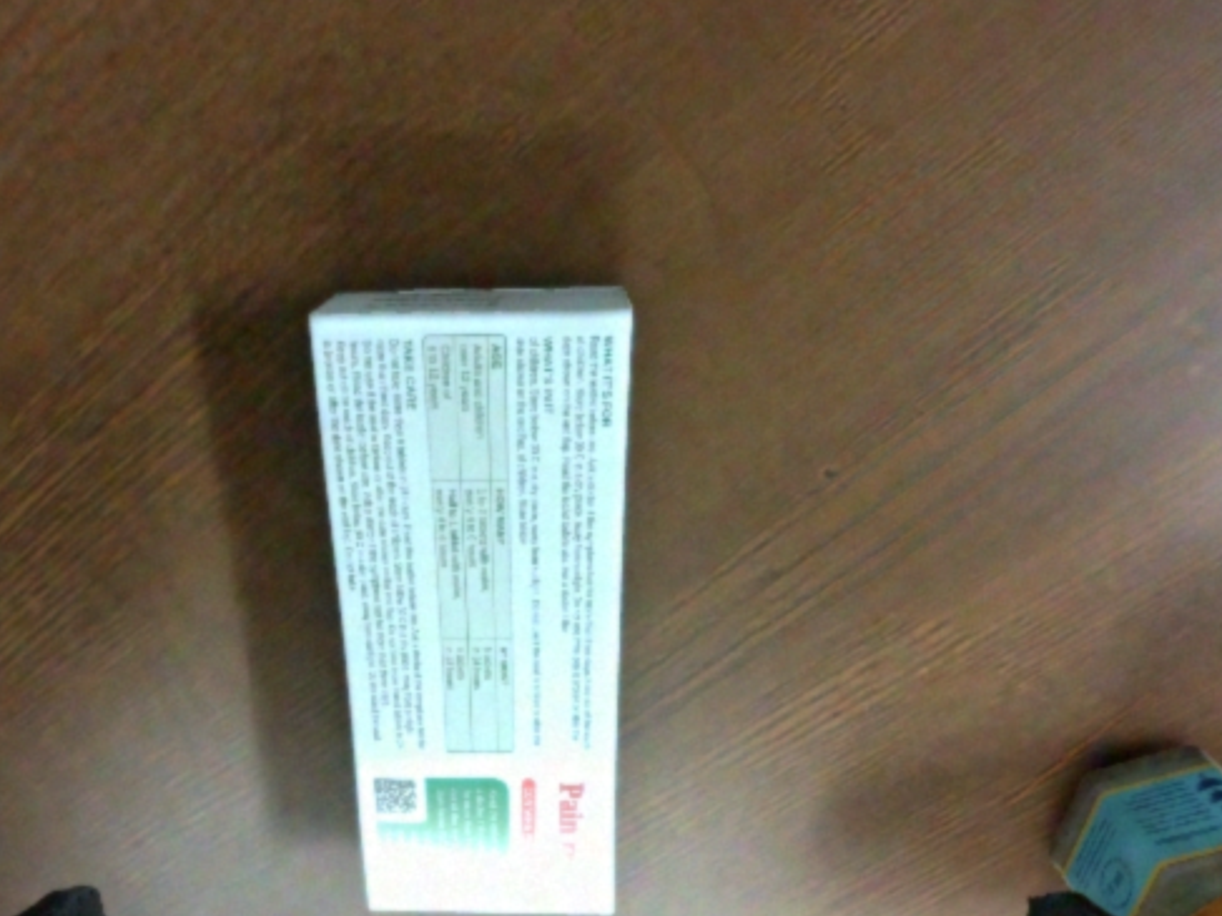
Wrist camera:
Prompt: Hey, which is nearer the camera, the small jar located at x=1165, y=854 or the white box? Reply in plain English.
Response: The white box is closer.

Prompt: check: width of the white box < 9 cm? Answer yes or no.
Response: Yes

